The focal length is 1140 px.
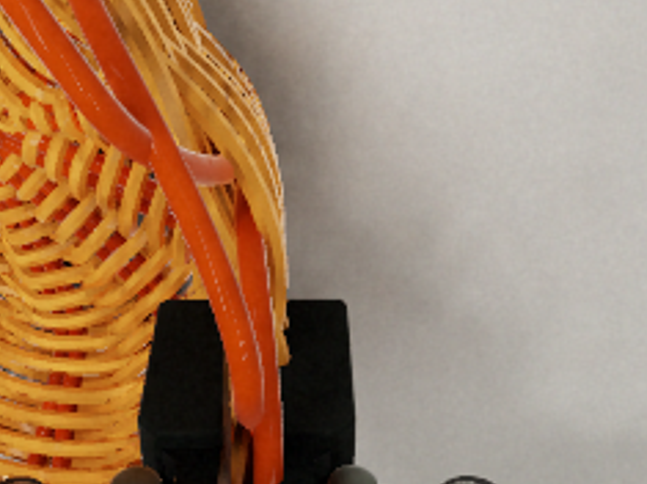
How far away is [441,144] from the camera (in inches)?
5.05

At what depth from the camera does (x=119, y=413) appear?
152mm

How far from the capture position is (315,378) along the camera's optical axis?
11.1cm

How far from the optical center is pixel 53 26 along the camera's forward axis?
7.9cm

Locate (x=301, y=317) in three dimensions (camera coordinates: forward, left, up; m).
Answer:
(0.119, 0.002, -0.008)

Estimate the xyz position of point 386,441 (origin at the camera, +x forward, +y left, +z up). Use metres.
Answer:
(0.158, -0.009, -0.028)

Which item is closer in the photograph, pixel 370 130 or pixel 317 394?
pixel 317 394

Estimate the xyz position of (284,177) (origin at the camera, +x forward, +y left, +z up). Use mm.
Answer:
(139, 5, 8)

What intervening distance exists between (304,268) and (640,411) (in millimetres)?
45

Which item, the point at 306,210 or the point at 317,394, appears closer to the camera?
the point at 317,394

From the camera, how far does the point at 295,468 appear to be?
104 millimetres

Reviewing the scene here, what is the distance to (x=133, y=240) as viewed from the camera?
0.474 feet

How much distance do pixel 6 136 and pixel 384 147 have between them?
0.157ft

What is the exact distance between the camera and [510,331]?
13.9 centimetres

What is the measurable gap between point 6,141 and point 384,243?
0.049 meters

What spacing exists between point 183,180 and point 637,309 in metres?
0.065

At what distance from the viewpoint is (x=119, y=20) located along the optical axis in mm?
94

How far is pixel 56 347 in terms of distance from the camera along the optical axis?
157 mm

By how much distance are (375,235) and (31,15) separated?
6.7cm
